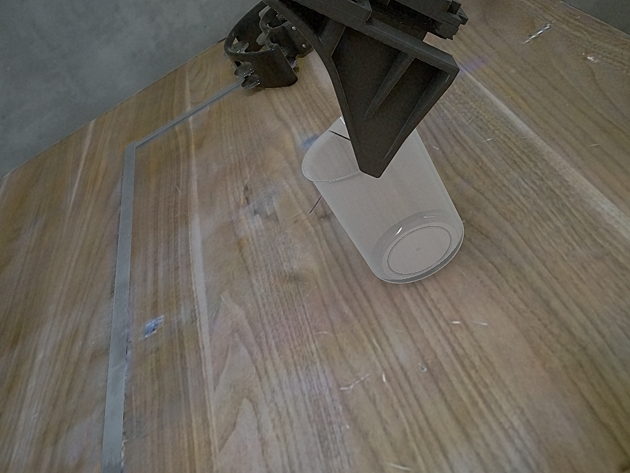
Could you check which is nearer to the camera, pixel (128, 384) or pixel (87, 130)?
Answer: pixel (128, 384)
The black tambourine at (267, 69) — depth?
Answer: The camera is 872 mm from the black tambourine at (267, 69).
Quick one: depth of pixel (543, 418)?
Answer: Depth: 371 mm.
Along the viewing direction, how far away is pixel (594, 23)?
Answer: Roughly 634 mm from the viewpoint.
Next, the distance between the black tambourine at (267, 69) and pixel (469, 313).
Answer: Straight line: 504 mm.
